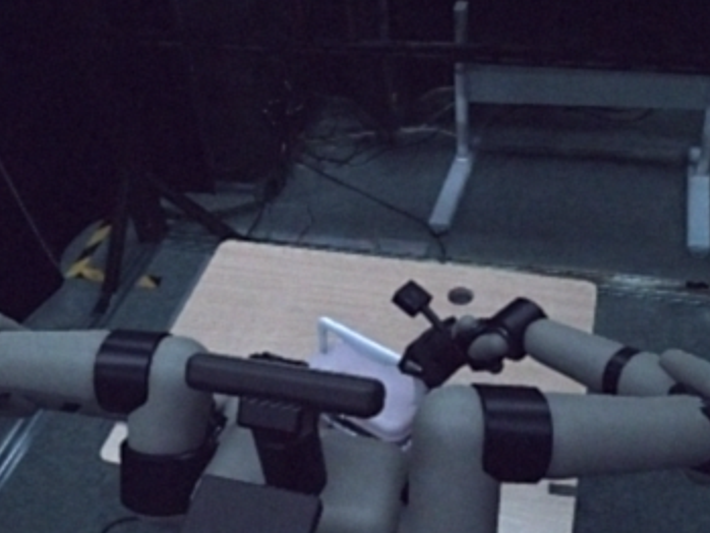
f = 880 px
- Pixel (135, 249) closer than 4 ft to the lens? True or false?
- false
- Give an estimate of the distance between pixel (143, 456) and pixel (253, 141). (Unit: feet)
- about 7.1 ft
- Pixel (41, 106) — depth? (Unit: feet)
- about 8.9 ft
